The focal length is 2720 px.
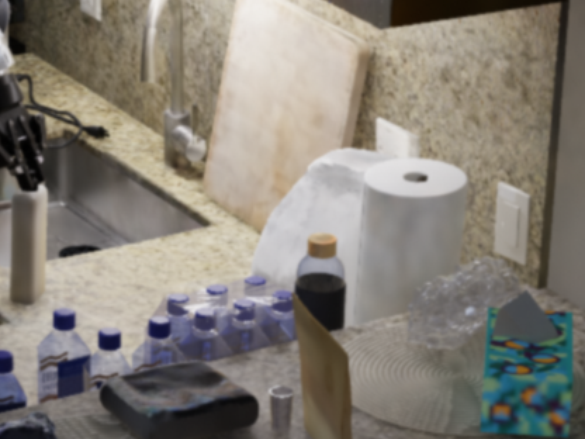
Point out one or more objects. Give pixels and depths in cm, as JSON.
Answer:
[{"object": "clear plastic bag", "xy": [447, 313], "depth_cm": 376.6}, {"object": "tissue box", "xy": [521, 329], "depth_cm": 357.4}, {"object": "brown paper bag", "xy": [328, 397], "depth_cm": 344.3}, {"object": "dark pouch", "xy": [207, 410], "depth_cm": 351.7}, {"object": "white soap bottle", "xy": [35, 217], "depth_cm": 415.3}]

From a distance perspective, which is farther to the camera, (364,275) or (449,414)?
(364,275)

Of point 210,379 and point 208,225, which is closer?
point 210,379

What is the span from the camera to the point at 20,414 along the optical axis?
3.596 m

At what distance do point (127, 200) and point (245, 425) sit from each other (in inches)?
50.59

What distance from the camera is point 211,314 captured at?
3763 mm

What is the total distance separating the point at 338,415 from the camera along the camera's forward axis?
3410 millimetres

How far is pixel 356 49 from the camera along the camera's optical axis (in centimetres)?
426.1

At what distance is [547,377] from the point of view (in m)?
3.549

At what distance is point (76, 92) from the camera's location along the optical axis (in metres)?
5.097

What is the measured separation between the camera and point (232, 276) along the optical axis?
433.5 centimetres

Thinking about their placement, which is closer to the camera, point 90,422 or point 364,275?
point 90,422

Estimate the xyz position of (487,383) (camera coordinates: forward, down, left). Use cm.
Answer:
(355.4, 21.4, -25.5)

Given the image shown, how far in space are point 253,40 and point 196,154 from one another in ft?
0.892

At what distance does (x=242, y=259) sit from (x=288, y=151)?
0.193m

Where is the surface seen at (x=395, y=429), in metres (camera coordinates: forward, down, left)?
(3.588, 0.277, -0.136)

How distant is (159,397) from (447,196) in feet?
2.071

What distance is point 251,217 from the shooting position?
451.7cm
